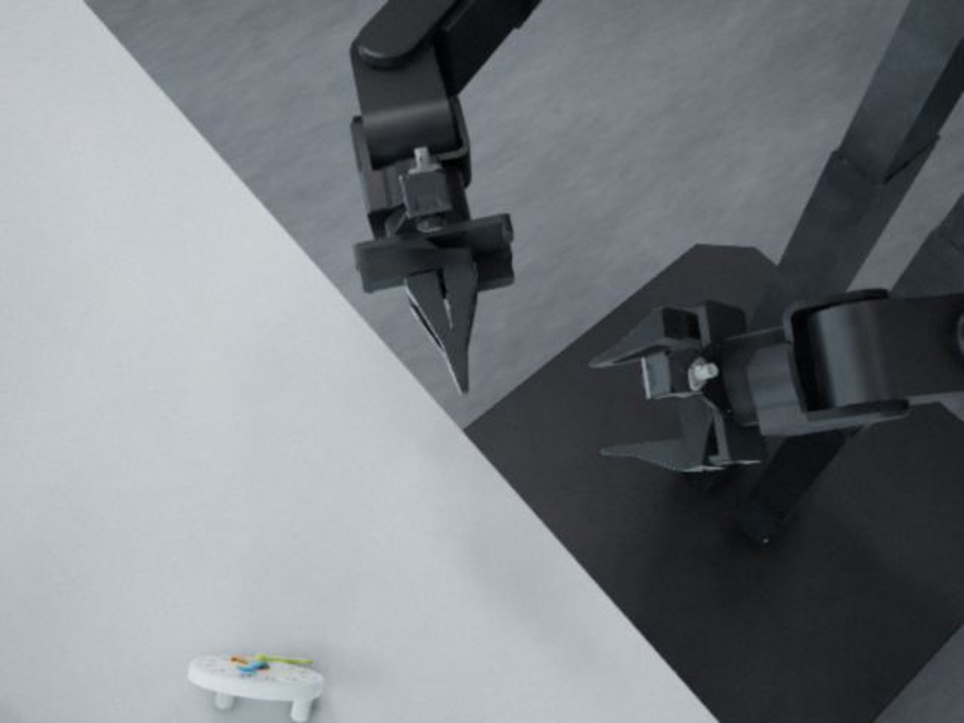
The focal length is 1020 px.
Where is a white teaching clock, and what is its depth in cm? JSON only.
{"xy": [216, 671], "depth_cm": 68.4}
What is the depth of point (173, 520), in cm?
81.3
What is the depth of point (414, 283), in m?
0.634
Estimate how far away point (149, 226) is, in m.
0.943
